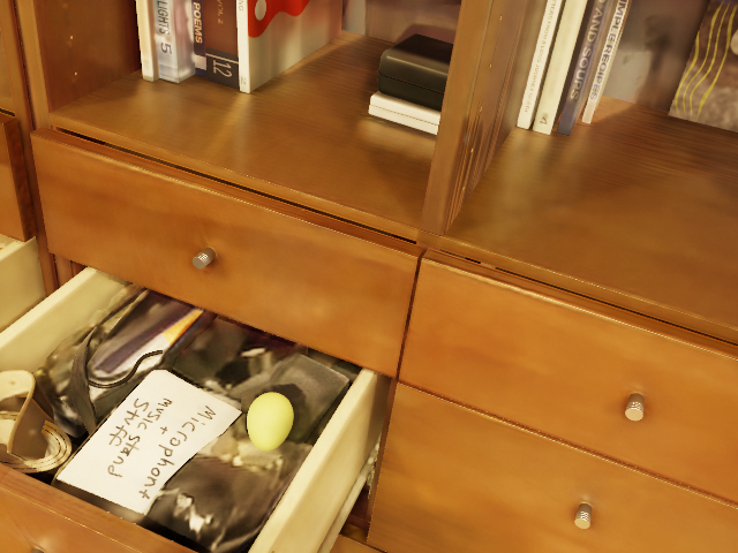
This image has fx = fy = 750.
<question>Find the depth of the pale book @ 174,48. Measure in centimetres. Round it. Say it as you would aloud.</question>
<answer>Seventy centimetres.</answer>
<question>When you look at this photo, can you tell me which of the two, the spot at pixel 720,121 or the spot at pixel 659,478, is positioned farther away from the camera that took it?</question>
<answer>The spot at pixel 720,121.</answer>
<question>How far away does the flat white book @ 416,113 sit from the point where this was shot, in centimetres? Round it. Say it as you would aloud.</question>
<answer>Sixty-nine centimetres.</answer>
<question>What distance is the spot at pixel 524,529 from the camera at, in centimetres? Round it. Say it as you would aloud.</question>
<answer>Sixty-five centimetres.</answer>
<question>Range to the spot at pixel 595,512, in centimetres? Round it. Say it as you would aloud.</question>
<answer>Sixty-one centimetres.</answer>
